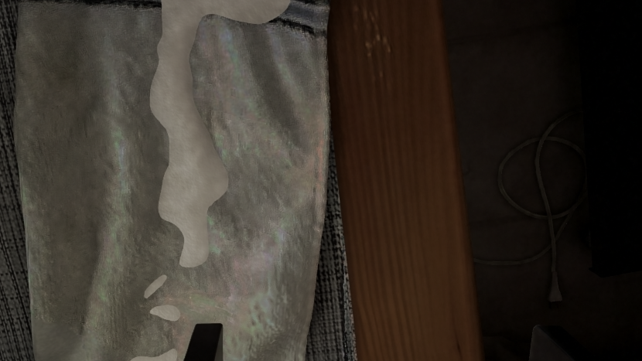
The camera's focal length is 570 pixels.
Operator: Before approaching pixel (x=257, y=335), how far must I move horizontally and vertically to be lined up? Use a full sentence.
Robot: To line the gripper up with pixel (x=257, y=335), it should move 4.0 centimeters to the left and 6.4 centimeters down.
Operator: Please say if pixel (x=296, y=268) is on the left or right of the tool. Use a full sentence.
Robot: Aligning the TCP with pixel (x=296, y=268) requires a shift to the left.
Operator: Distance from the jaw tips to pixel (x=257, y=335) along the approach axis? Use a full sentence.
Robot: In the pointing direction, the distance still to close between the jaws and pixel (x=257, y=335) is 13.0 centimeters.
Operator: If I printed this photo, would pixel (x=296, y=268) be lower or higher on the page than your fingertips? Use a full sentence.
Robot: In the photo, pixel (x=296, y=268) appears higher than the fingertips.
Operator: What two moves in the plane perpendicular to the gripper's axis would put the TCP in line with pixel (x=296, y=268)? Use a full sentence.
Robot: The sideways and vertical offset from the gripper's axis to pixel (x=296, y=268) is 1.8 centimeters to the left and 2.7 centimeters down.
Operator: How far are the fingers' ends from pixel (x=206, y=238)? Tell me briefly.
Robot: Distance from the fingertips to pixel (x=206, y=238): 15.9 centimeters.
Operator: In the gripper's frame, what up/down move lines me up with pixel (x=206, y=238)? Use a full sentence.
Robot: In the gripper's frame, the vertical correction needed to align with pixel (x=206, y=238) is 1.3 centimeters down.
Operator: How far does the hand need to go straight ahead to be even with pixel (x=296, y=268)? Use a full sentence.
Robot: The approach depth from the fingertips to pixel (x=296, y=268) is about 13.2 centimeters.
